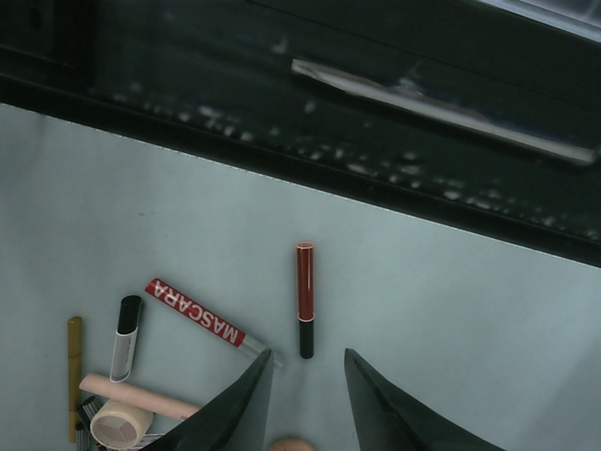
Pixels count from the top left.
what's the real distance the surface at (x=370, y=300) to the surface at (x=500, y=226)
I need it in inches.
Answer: 5
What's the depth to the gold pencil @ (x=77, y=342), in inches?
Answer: 8
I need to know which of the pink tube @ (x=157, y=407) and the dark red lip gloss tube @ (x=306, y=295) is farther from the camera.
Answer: pink tube
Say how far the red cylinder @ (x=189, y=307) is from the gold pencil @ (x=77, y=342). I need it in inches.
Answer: 5
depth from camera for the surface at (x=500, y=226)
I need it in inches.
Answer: 7
